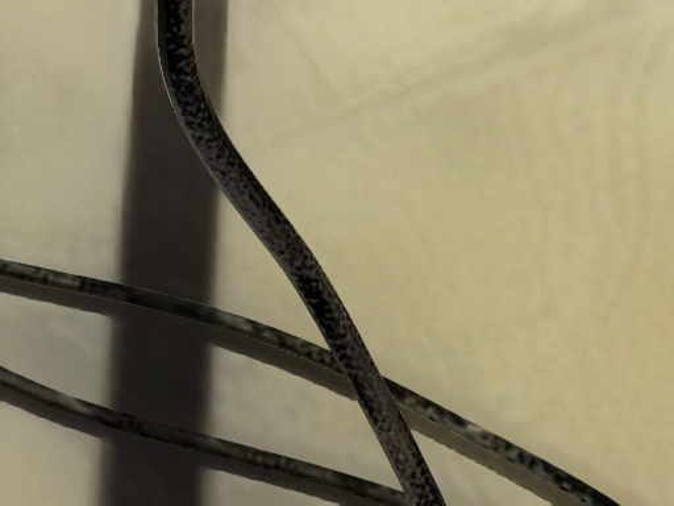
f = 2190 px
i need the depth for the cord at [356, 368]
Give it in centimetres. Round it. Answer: About 48 centimeters from the camera.
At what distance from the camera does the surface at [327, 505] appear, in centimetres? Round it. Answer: Somewhere near 74 centimeters.
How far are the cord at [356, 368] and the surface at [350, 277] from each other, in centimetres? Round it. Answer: It comes to 30 centimeters.
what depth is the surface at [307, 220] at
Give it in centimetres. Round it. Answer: 79 centimeters, roughly.
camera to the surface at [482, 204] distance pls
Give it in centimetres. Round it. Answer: Somewhere near 80 centimeters.
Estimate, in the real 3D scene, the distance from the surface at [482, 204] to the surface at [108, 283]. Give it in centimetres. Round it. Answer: 14 centimeters or so.
